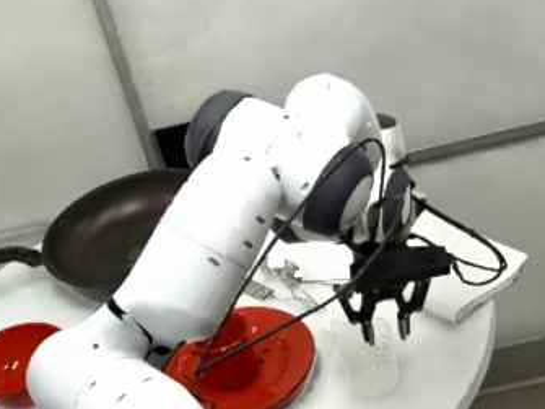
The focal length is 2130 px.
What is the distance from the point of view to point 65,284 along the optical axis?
10.843 ft

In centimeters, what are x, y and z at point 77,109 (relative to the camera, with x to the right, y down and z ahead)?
(-33.9, -16.4, 370.3)

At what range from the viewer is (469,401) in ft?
9.628

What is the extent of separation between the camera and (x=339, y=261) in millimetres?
3253

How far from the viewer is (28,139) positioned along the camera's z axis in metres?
3.733

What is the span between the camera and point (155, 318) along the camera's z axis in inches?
88.01

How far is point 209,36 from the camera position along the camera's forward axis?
11.874ft

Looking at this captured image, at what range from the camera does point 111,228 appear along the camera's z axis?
3475mm

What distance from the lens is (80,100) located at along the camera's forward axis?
369.2cm

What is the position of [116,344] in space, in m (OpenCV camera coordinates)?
(-0.166, 0.148, 2.262)

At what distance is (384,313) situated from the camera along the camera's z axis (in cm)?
311.7
